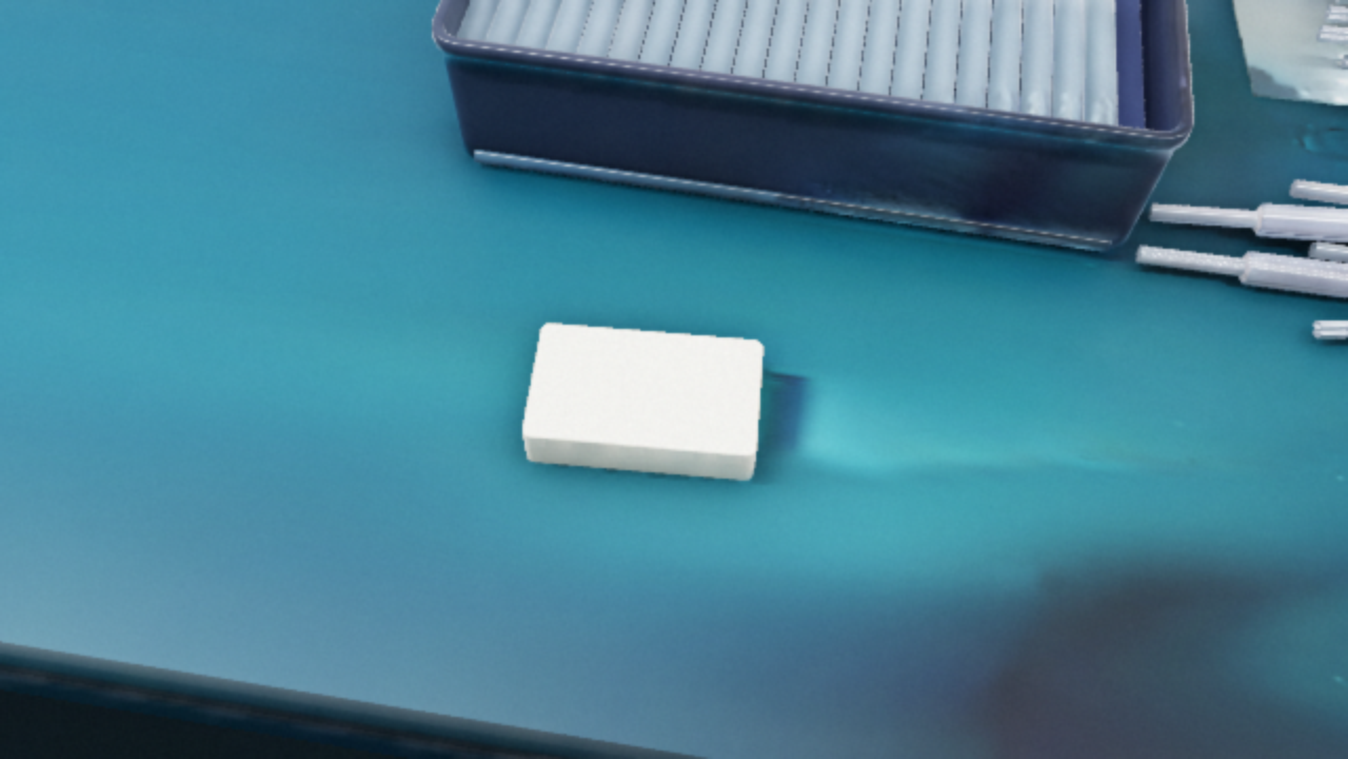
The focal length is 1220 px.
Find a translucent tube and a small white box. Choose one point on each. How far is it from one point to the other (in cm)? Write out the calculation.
Translucent tube: at (1300, 277), depth ≈ 44.0 cm
Small white box: at (641, 403), depth ≈ 40.0 cm
Gap in the image plane ≈ 24.1 cm
Depth gap = 44.0 - 40.0 = 4.0 cm
Distance = sqrt(gap in the image plane^2 + depth gap^2) = sqrt(24.1^2 + 4.0^2) = 24.4 cm
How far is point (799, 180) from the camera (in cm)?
45.7
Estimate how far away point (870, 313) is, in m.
0.443
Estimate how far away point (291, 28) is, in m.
0.522
